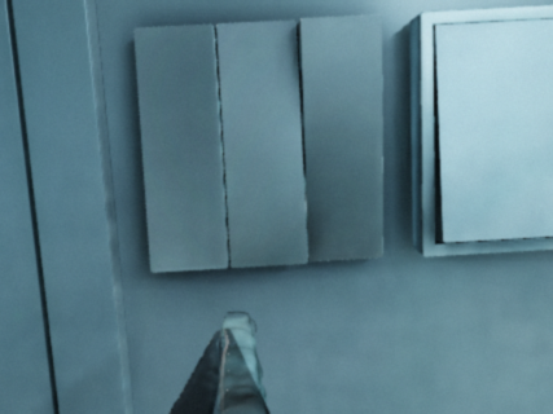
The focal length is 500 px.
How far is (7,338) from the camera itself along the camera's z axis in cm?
18.0

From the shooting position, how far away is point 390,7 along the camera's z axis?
0.180 m

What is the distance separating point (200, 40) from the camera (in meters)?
0.171

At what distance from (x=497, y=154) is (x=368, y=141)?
4.5 centimetres

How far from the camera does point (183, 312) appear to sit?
7.53 inches

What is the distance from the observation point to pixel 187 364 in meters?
0.194

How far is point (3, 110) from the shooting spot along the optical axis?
0.557 feet

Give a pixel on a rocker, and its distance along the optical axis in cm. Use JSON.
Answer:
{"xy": [270, 98], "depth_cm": 17.3}

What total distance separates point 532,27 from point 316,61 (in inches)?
2.95

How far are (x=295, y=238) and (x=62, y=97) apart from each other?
0.309 ft

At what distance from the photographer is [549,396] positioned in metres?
0.203

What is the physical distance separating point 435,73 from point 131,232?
0.124 meters

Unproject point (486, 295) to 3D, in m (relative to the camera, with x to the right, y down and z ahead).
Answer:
(0.082, 0.035, 0.196)

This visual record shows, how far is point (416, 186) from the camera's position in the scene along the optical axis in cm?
18.4

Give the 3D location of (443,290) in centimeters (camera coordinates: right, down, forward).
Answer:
(6.5, 3.3, 19.5)

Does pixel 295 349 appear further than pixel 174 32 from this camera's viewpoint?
Yes

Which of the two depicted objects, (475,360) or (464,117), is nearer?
(464,117)
